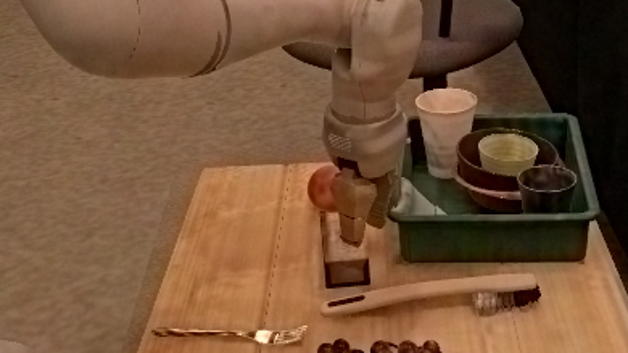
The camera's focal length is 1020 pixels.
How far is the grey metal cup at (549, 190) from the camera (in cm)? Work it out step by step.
Physical span ≈ 7.0 cm
Edge pixels: (520, 190), (574, 190)
Apparent span = 574 - 520 = 54 px
Distance = focal length · physical span / apparent span = 1020 · 7.0 / 54 = 132.2 cm
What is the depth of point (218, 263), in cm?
136.6
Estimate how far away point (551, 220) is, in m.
1.276
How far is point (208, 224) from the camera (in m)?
1.465
